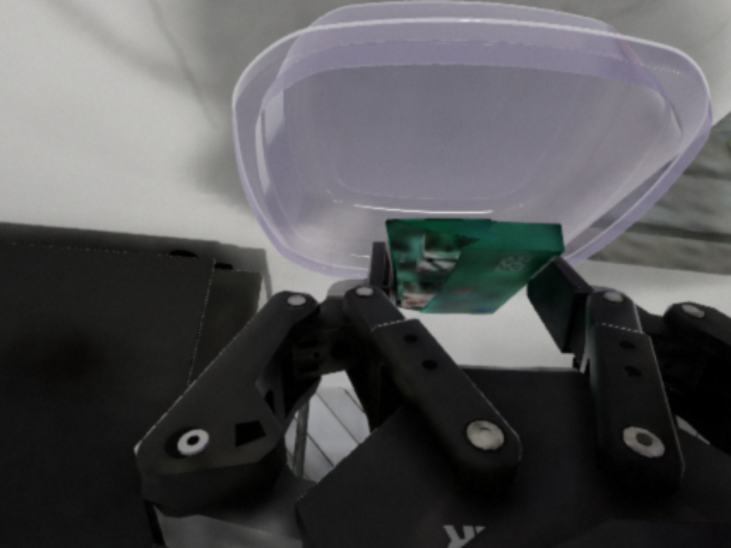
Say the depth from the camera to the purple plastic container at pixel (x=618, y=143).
0.180 metres
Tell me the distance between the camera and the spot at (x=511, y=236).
0.137 metres
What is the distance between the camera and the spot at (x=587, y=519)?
0.067 metres
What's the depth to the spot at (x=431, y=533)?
0.065 metres
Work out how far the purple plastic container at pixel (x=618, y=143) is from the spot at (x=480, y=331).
0.350 metres
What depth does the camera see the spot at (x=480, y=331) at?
0.508 metres
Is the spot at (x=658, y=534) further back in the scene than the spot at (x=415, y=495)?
No
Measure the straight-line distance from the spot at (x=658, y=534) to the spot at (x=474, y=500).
0.033 metres
